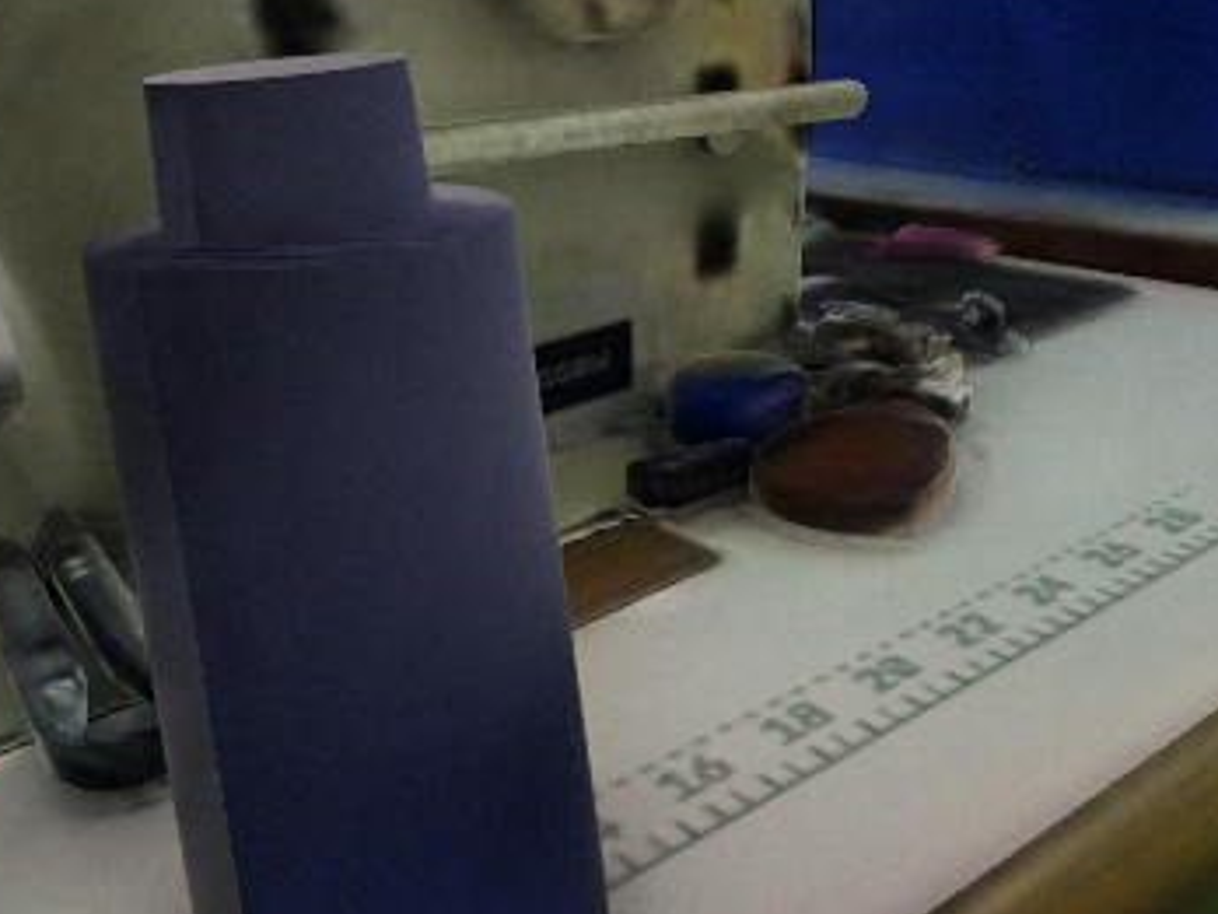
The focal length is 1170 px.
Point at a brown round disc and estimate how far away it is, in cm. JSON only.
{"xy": [810, 485], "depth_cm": 22.7}
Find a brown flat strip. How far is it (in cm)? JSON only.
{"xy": [596, 590], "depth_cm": 21.1}
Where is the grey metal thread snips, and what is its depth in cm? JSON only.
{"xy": [92, 765], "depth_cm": 16.7}
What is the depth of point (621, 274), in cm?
27.3
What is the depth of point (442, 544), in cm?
9.8
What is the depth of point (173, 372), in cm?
9.2
